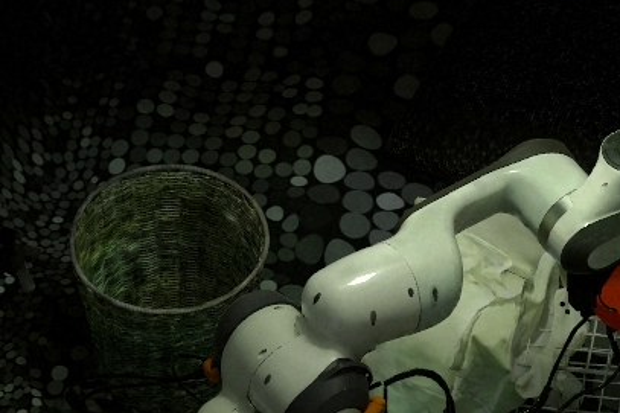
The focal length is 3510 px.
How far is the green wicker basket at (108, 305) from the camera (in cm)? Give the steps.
Actual size ≈ 26.1 cm
Edges: (79, 290), (269, 244)
Size in the image = √((269 - 79)² + (290 - 244)²) = 195 px
Distance from the camera = focal length · actual size / size in the image = 3510 · 26.1 / 195 = 469.8 cm
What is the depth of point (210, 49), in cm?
532.3
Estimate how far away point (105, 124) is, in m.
5.206
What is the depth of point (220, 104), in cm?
525.6
